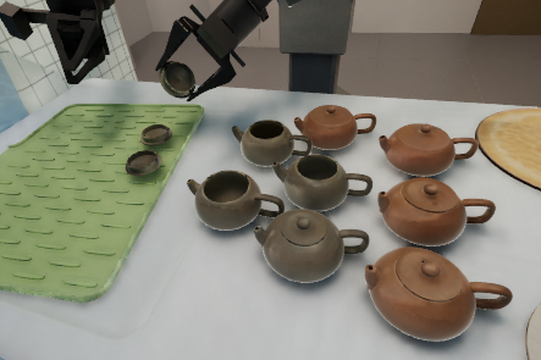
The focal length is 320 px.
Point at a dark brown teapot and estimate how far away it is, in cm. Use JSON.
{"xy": [325, 259], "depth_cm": 29.4}
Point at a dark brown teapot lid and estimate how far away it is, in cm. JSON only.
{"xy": [305, 226], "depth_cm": 30.2}
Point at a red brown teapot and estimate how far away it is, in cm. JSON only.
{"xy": [461, 310], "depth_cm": 24.6}
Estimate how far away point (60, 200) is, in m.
0.44
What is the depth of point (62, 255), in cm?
37.0
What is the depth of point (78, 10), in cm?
46.0
